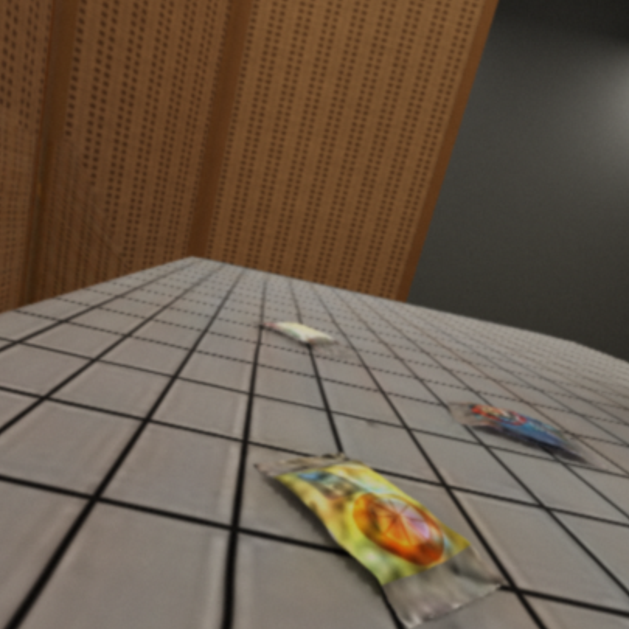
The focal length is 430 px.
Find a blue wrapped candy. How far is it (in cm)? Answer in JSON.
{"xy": [527, 423], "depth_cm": 22.7}
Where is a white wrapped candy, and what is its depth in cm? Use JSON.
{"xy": [302, 334], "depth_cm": 32.3}
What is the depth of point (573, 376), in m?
0.434
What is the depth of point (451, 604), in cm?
10.3
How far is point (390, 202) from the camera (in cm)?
127.8
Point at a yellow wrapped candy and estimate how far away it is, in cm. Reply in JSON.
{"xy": [398, 555], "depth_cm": 10.9}
